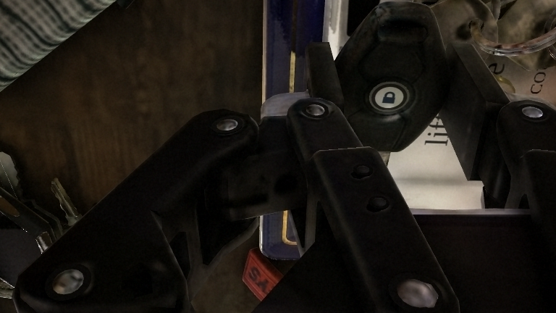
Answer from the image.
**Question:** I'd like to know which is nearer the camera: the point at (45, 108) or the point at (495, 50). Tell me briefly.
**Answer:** The point at (495, 50) sits closer.

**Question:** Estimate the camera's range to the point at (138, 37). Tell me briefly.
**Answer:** Depth: 208 millimeters.

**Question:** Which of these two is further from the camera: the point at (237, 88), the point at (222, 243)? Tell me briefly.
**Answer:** The point at (237, 88) is deeper.

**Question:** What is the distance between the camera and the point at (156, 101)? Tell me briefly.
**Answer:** The point at (156, 101) sits about 223 millimeters away.

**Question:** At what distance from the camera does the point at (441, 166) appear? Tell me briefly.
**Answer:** The camera is 234 millimeters from the point at (441, 166).

